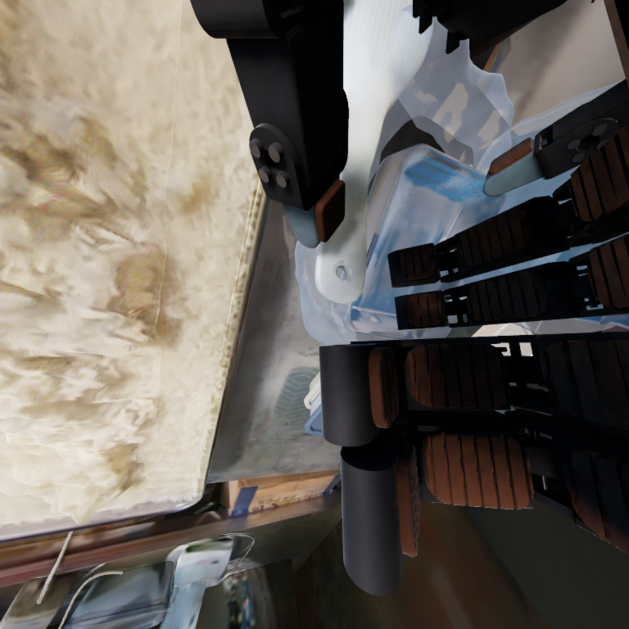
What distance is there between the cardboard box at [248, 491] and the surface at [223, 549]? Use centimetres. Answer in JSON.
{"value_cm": 10.0}
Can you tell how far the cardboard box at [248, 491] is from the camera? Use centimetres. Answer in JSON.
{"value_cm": 36.4}
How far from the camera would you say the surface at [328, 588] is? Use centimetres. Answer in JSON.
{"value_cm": 49.4}
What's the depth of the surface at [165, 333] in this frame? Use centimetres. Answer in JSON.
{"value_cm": 14.9}
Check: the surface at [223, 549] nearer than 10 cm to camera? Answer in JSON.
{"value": false}
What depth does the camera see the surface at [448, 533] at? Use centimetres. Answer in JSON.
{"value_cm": 52.7}
